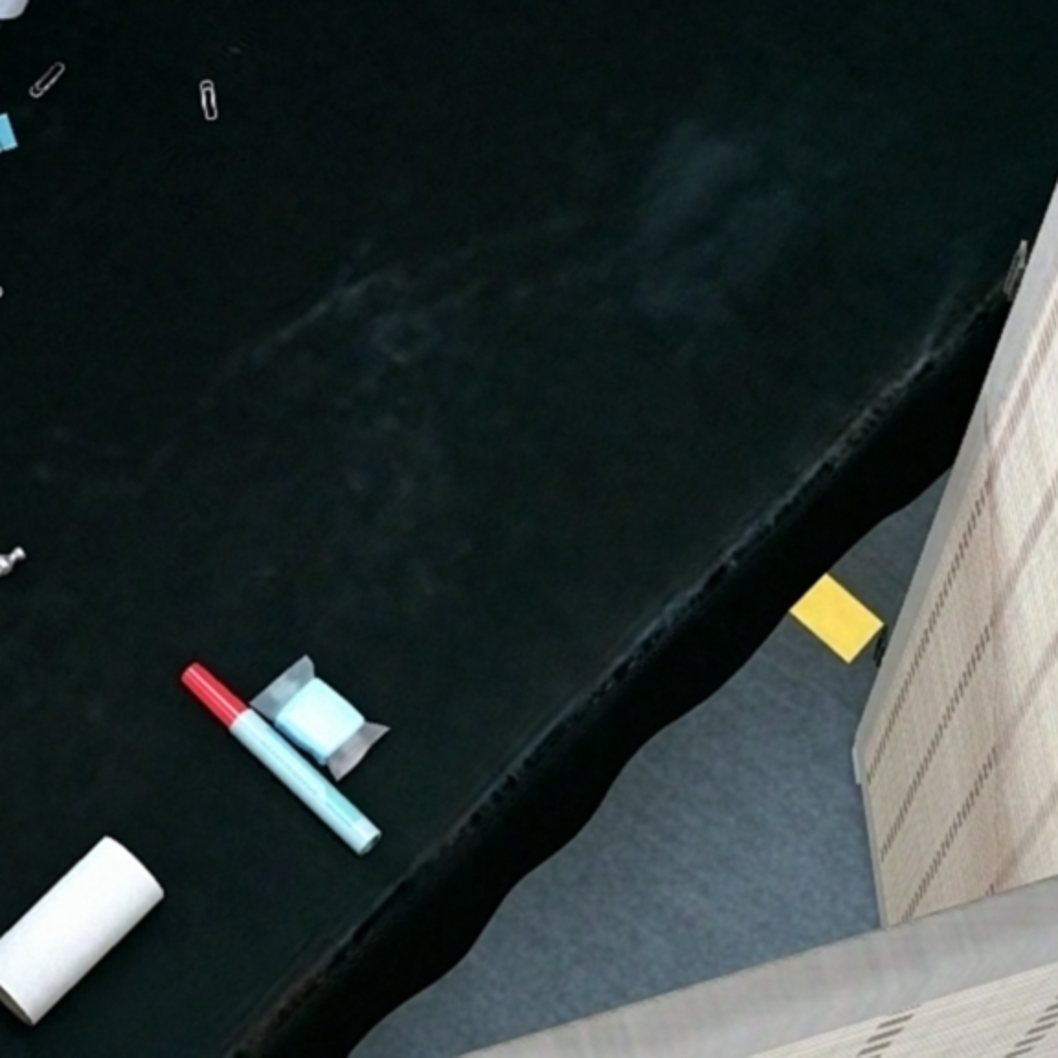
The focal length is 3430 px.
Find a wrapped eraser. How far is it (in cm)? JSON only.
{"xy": [337, 746], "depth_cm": 192.3}
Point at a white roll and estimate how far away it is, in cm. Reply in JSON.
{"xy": [21, 957], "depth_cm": 183.5}
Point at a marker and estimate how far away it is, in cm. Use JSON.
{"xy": [287, 759], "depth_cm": 191.3}
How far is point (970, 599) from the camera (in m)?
2.191
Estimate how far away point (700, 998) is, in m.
0.916
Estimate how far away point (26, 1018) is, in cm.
185.7
